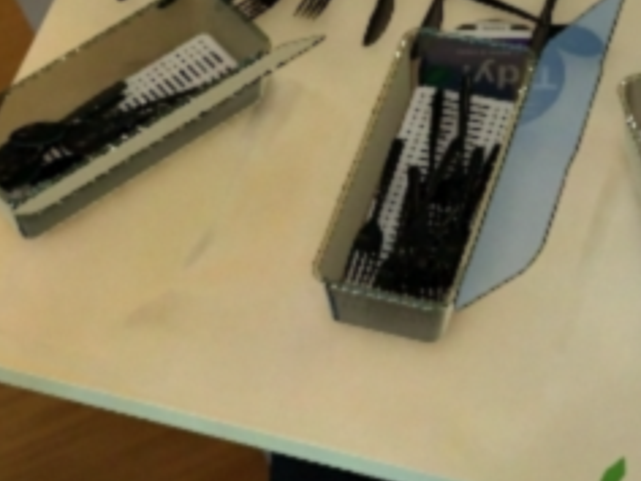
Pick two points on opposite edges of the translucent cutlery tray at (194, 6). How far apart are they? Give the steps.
True span: about 11.9 cm
Opposite edges: (103, 29), (176, 151)
Apparent span = sqrt((176 - 103)^2 + (151 - 29)^2) = 142 px
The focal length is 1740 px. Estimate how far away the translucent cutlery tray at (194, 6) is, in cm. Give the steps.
Distance = focal length * true span / apparent span = 1740 * 11.9 / 142 = 145.8 cm
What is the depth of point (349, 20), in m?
1.509
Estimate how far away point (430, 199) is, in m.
1.365
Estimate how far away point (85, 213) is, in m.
1.445
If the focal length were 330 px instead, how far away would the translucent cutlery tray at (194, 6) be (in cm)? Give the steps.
Distance = focal length * true span / apparent span = 330 * 11.9 / 142 = 27.7 cm
